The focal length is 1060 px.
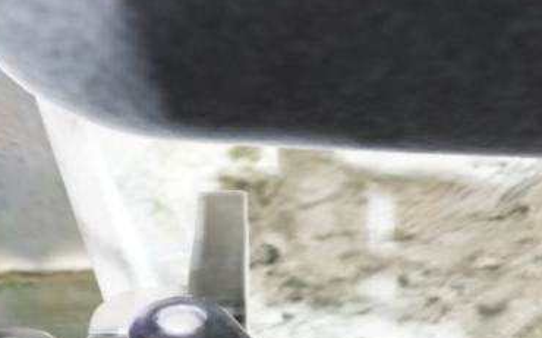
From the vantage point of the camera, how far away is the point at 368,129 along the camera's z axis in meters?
0.123

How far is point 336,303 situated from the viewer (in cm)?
25.5

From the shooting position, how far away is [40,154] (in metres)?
1.690

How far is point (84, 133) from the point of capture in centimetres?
21.2

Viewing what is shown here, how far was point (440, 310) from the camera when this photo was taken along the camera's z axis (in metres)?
0.257

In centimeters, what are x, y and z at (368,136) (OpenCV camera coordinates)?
(1.1, -0.4, 12.5)

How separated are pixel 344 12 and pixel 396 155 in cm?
10.8

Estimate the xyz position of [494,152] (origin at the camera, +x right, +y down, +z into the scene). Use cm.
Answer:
(2.7, -0.2, 12.8)

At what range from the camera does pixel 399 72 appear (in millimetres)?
115

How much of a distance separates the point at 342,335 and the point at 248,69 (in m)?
0.162

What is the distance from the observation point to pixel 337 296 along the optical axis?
0.253m

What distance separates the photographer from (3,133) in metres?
1.654

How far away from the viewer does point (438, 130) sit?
4.86 inches

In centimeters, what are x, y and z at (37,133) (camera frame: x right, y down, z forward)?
(-35.9, -5.4, 165.3)
